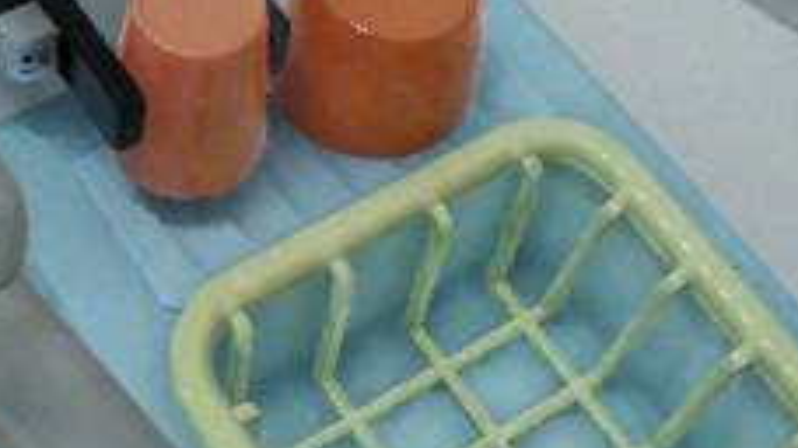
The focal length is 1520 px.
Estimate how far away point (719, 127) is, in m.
0.542
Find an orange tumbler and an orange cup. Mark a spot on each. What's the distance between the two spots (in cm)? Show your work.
Orange tumbler: at (176, 12), depth ~ 33.6 cm
Orange cup: at (376, 26), depth ~ 37.3 cm
Offset in the image plane ~ 4.9 cm
Depth offset = 37.3 - 33.6 = 3.7 cm
Straight-line distance = sqrt(offset in the image plane**2 + depth offset**2) = sqrt(4.9**2 + 3.7**2) = 6.1 cm
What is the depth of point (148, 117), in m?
0.351
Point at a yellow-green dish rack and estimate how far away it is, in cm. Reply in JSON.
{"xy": [271, 274], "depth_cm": 37.7}
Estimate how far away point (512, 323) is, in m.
0.442
